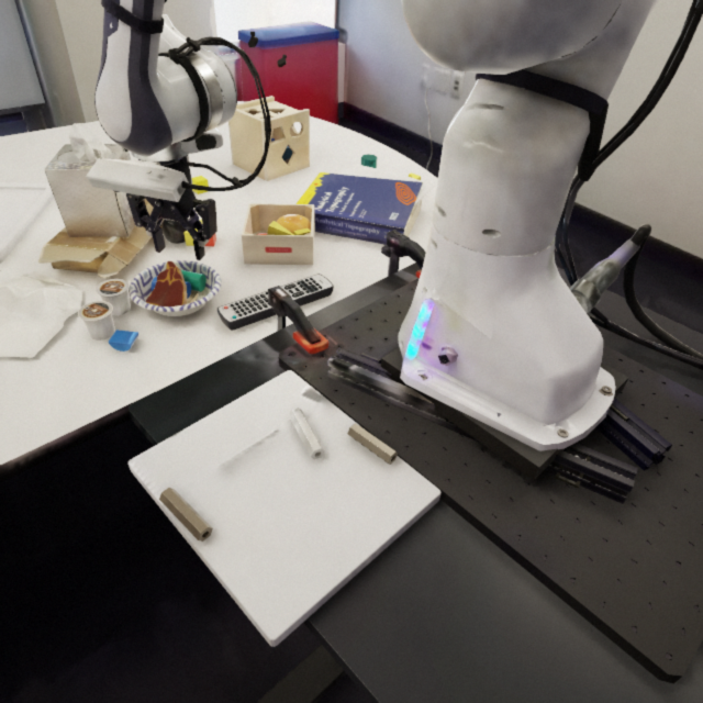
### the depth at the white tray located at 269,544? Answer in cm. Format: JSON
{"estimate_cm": 45.2}

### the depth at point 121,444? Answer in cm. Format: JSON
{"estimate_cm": 166.9}

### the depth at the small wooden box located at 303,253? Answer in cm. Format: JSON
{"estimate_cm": 105.3}

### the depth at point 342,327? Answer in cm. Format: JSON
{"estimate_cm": 67.0}

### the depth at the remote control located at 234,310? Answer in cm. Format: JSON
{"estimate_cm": 91.7}

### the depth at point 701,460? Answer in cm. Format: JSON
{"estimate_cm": 53.5}

